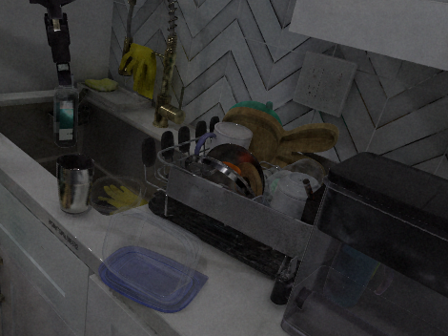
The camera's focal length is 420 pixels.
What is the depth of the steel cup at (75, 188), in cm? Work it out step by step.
True size ≈ 11.6 cm
Opposite edges: (75, 153), (75, 214)
Size in pixels = 214 − 153 = 61 px
Depth = focal length × true size ÷ size in pixels = 420 × 11.6 ÷ 61 = 79.9 cm
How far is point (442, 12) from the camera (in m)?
0.539
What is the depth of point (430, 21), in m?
0.551
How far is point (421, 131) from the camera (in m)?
0.879
